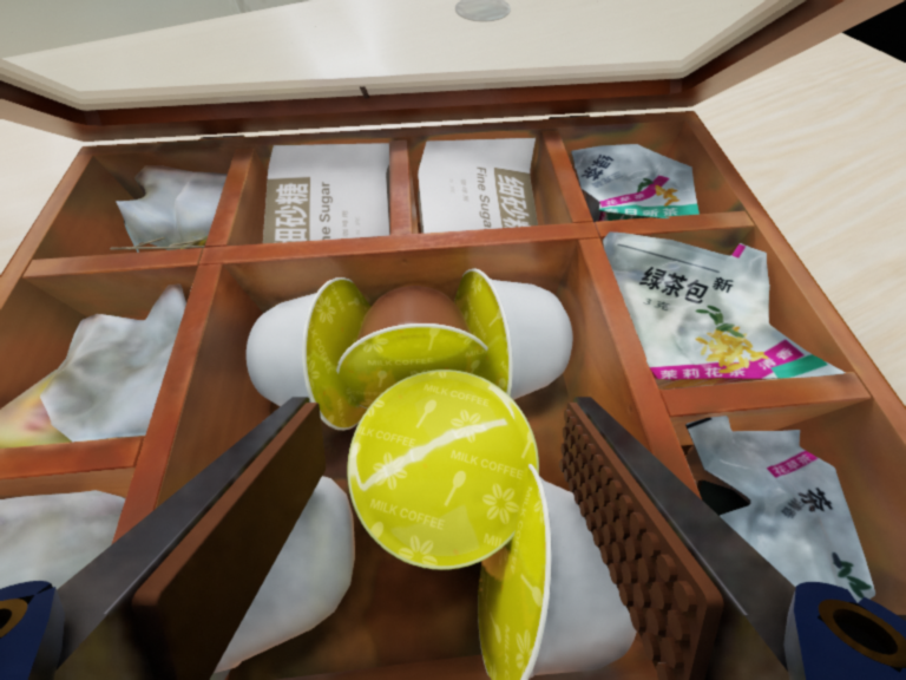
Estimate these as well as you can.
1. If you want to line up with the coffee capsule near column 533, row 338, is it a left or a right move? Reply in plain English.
My answer: right.
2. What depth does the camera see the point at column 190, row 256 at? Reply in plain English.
Its depth is about 12.1 cm.
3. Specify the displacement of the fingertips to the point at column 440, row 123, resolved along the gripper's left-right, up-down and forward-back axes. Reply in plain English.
You'd move 0.5 cm to the left, 12.5 cm up and 17.9 cm forward.
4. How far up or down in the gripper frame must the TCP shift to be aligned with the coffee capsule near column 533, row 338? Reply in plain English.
The coffee capsule near column 533, row 338 is 2.0 cm up.
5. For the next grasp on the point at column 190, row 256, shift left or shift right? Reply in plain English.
Left.
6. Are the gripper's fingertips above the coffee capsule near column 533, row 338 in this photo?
No.
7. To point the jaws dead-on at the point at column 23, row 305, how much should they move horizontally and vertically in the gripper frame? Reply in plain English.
13.6 cm to the left and 3.0 cm up, roughly.
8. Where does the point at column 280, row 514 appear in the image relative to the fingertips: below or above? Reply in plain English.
The point at column 280, row 514 appears below the fingertips in the image.
